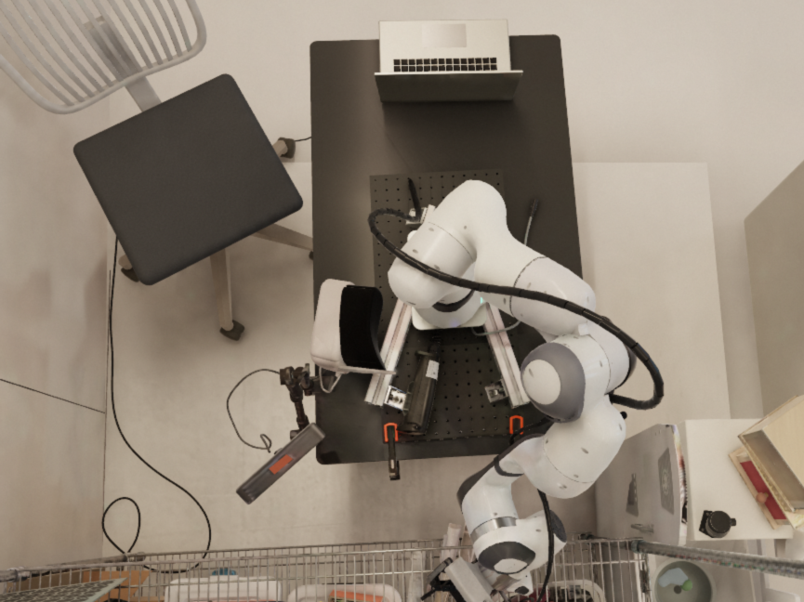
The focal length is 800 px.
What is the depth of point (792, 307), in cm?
230.3
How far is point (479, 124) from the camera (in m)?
1.88
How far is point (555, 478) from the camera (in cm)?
126.4
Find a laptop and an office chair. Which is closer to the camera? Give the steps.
Laptop: pixel (445, 67), depth ~ 188.8 cm
Office chair: pixel (172, 180), depth ~ 211.0 cm
Depths: 188.8 < 211.0
Closer: laptop
